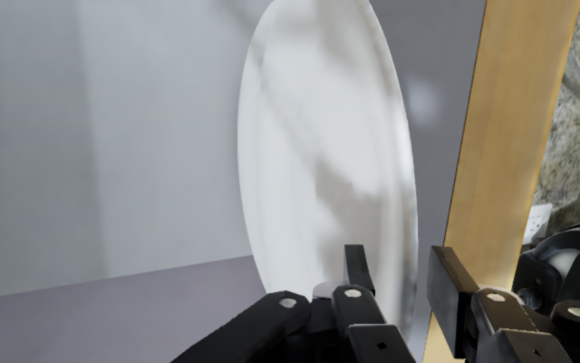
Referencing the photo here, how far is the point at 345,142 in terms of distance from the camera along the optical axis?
238 millimetres

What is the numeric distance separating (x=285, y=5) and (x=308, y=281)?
19.3cm

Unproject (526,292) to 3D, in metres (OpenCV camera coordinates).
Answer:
(0.351, 0.165, 0.640)

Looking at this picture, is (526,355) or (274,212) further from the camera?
(274,212)

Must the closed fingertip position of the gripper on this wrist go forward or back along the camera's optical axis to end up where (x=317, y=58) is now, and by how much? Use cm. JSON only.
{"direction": "forward", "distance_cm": 10.2}

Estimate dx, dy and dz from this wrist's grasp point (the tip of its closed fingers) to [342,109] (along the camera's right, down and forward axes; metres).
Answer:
(-0.011, -0.074, 0.074)

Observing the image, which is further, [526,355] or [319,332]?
[319,332]

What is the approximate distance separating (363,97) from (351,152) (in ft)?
0.12

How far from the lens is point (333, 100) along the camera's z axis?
0.25m

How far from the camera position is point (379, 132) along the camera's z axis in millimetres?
189

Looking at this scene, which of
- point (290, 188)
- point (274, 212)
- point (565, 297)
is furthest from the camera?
point (565, 297)

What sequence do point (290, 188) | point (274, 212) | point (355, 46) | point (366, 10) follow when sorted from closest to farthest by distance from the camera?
point (366, 10) → point (355, 46) → point (290, 188) → point (274, 212)

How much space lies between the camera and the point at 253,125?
421 millimetres

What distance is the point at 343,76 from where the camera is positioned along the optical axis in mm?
233

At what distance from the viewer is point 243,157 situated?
17.42 inches

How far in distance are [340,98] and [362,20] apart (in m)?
0.07

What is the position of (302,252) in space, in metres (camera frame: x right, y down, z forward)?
(0.009, 0.055, 0.334)

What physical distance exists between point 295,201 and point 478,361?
0.783 feet

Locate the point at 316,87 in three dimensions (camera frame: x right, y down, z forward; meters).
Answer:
(0.017, -0.061, 0.278)

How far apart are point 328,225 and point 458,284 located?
146 mm

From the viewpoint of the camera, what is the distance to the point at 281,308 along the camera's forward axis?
11.3 cm

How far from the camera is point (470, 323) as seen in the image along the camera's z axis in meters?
0.12

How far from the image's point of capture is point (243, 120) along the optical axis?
0.43 metres

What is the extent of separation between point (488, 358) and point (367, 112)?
0.418 feet

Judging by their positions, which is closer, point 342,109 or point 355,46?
point 355,46

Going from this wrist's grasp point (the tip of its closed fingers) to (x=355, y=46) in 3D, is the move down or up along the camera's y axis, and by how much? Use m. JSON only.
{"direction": "up", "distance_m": 0.095}

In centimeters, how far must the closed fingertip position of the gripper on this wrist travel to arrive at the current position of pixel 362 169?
6.7
